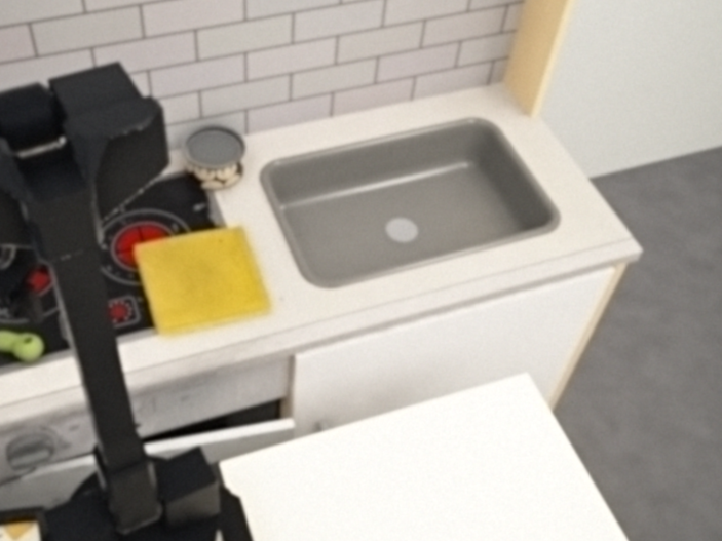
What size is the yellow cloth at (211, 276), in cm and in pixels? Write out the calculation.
True size ≈ 10.9 cm
Edges: (145, 291), (257, 266)
Size in pixels = √((257 - 145)² + (291 - 266)²) = 115 px
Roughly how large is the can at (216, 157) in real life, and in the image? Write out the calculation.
True size ≈ 6.3 cm
Edges: (183, 157), (244, 157)
Size in pixels = 244 - 183 = 61 px
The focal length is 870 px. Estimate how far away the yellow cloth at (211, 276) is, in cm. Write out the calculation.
Depth = focal length · true size / size in pixels = 870 · 10.9 / 115 = 82.5 cm
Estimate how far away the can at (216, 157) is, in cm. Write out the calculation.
Depth = focal length · true size / size in pixels = 870 · 6.3 / 61 = 89.9 cm
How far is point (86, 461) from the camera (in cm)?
82.5
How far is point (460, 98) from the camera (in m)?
1.03
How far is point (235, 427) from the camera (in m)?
1.28
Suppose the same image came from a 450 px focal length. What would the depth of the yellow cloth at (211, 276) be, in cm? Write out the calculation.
Depth = focal length · true size / size in pixels = 450 · 10.9 / 115 = 42.7 cm
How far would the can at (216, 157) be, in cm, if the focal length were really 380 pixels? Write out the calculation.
Depth = focal length · true size / size in pixels = 380 · 6.3 / 61 = 39.2 cm
